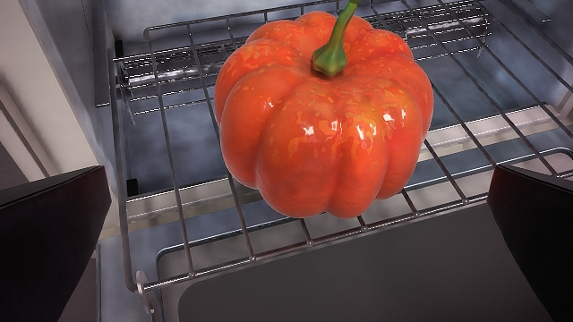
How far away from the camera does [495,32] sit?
30.9cm

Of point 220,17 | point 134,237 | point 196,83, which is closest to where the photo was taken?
point 134,237

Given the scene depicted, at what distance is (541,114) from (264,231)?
0.188 metres

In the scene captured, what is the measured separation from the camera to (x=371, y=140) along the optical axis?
0.135 meters

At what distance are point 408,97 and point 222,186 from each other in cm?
12.1

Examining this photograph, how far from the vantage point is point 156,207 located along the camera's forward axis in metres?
0.223

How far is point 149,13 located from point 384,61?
247 mm

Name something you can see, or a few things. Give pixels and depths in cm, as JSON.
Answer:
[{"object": "oven wire rack", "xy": [363, 228], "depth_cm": 17.1}, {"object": "orange pumpkin", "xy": [309, 145], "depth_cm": 13.5}]

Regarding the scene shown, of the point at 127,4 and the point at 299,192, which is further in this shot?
the point at 127,4

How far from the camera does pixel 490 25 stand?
312mm

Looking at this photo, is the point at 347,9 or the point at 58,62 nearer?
the point at 347,9

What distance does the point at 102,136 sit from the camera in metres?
0.212

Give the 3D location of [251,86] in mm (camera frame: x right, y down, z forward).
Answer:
(-12, -25, 143)

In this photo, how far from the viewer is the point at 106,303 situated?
191 mm

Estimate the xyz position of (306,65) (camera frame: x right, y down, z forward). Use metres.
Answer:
(0.007, -0.034, 0.156)

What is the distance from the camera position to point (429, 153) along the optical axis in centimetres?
25.8

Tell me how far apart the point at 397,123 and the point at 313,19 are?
0.184 ft

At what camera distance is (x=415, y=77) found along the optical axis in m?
0.149
